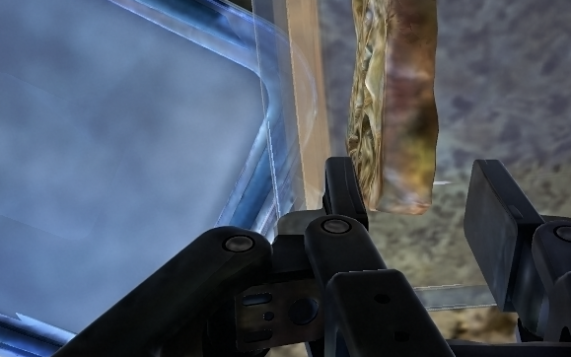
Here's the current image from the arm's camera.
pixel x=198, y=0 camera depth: 22.9 cm.
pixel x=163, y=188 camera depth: 26.0 cm.
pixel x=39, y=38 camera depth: 23.8 cm.
